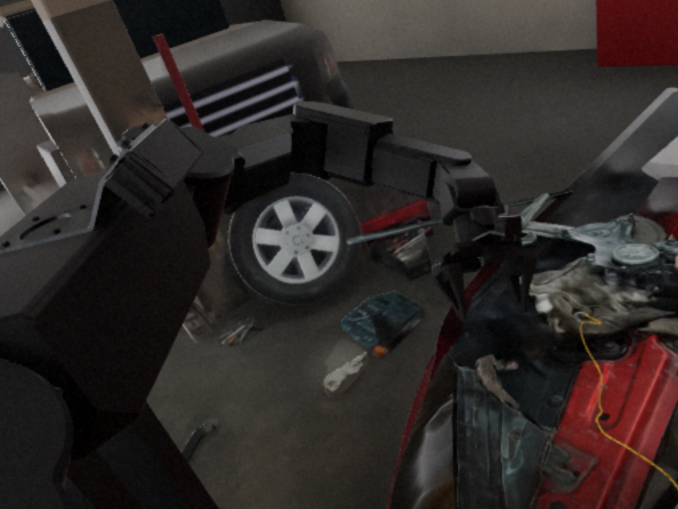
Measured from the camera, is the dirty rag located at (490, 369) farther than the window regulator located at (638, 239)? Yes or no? no
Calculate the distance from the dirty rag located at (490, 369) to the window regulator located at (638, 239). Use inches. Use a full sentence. The segment joining the dirty rag located at (490, 369) and the window regulator located at (638, 239) has a length of 14.4 inches.
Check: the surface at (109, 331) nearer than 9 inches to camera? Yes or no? no
